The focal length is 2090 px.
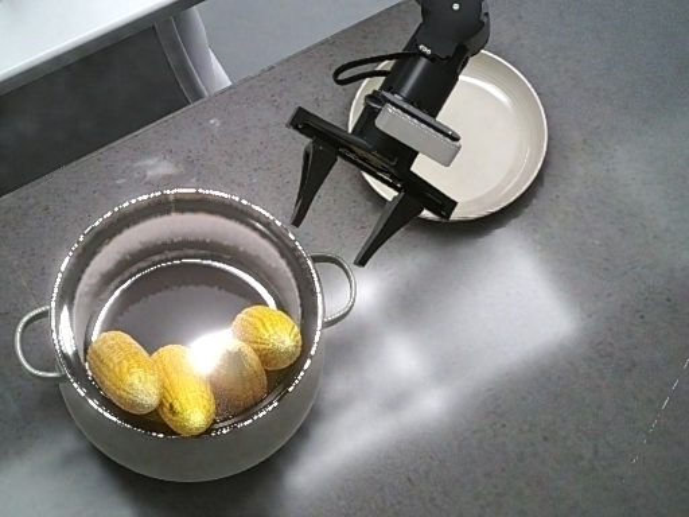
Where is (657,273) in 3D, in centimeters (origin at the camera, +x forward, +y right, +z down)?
(205.2, 30.8, 1.5)

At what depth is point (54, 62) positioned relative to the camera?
2.244 meters

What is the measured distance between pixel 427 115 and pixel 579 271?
1.169 ft

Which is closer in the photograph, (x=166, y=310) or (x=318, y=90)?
(x=166, y=310)

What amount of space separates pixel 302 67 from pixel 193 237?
0.854 ft

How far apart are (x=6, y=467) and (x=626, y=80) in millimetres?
739

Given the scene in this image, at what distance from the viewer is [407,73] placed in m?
1.805

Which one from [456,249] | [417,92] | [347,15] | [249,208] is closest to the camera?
[417,92]

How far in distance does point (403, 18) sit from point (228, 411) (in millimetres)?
513

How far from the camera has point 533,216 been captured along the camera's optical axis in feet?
6.802

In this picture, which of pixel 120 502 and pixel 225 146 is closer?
pixel 120 502

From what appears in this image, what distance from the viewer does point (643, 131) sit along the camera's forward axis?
2.116 meters

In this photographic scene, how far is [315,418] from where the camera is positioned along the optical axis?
1979 millimetres

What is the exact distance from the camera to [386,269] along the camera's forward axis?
204.4cm

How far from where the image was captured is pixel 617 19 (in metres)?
2.169

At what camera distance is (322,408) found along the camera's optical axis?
1.983 m

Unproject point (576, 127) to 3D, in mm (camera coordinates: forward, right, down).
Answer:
(2116, 235, -133)
